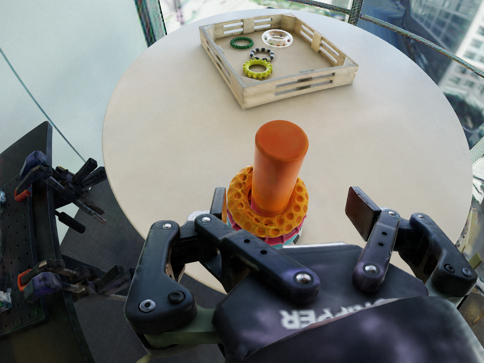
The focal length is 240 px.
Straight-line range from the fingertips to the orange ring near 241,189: 0.09 metres.
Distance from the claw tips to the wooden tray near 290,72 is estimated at 0.43 metres.
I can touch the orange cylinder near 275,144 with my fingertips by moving 0.01 metres to the left, 0.03 metres up and 0.01 metres forward.
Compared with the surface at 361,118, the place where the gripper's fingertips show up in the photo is lower.
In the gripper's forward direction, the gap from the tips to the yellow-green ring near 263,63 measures 0.42 metres.
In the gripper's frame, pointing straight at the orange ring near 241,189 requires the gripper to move down.
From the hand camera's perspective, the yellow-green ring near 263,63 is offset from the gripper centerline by 0.12 metres up.
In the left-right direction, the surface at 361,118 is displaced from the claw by 0.21 metres to the right.
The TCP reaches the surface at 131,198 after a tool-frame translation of 0.21 metres to the left, 0.09 metres down and 0.17 metres forward.
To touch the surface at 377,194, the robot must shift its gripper 0.20 metres to the right, 0.09 metres down and 0.17 metres forward.
